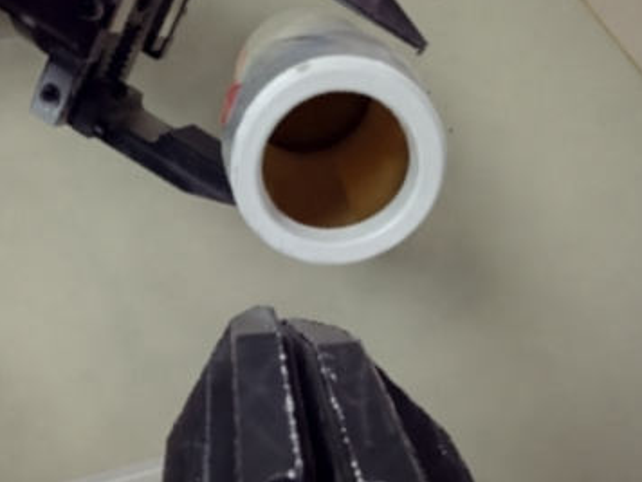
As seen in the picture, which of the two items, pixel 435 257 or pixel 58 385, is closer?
pixel 58 385

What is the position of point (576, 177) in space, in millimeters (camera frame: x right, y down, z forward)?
(110, -27, 281)

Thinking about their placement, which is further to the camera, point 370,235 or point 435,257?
point 435,257

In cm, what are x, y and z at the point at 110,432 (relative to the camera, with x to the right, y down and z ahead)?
(-8.3, 7.5, 22.7)

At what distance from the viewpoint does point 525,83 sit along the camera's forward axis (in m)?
0.29

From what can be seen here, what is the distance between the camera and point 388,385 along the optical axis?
0.08 m

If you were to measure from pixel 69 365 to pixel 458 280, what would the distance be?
0.16 m

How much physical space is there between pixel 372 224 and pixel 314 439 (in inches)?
2.89

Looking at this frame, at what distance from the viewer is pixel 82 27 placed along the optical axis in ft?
0.50

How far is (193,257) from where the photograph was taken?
0.25 meters

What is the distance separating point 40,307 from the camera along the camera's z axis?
0.24 metres

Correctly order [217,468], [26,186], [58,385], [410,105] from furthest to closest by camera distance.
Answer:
[26,186] → [58,385] → [410,105] → [217,468]

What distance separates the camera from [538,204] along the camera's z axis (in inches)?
10.82

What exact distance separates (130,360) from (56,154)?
0.10 meters

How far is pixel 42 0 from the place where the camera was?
0.498ft

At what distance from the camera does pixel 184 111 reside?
0.884ft

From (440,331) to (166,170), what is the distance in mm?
133

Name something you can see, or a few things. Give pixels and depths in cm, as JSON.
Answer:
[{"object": "jar", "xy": [356, 150], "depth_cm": 21.1}]
